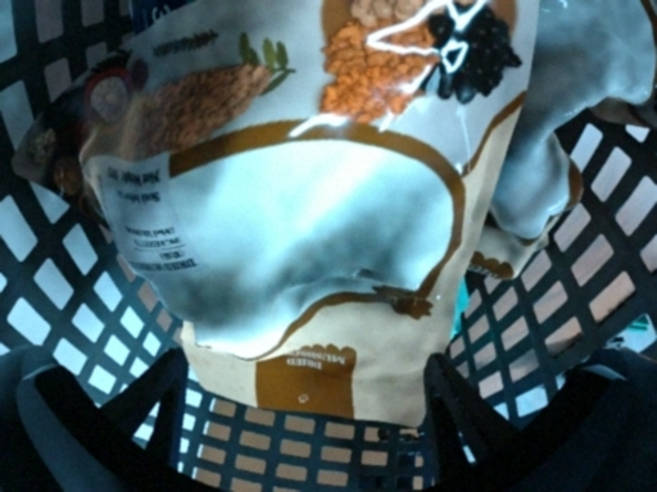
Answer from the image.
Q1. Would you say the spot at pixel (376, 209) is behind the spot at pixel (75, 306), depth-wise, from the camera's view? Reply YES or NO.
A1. NO.

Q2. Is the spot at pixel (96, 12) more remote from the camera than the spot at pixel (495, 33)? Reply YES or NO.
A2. YES.

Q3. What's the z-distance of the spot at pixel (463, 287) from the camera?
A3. Its depth is about 6.9 in.

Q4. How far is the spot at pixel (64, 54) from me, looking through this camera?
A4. About 2.5 in from the camera.

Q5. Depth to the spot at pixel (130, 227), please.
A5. It's roughly 2.5 in from the lens.

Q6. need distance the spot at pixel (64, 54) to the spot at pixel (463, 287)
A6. Around 9.6 in, point to point.

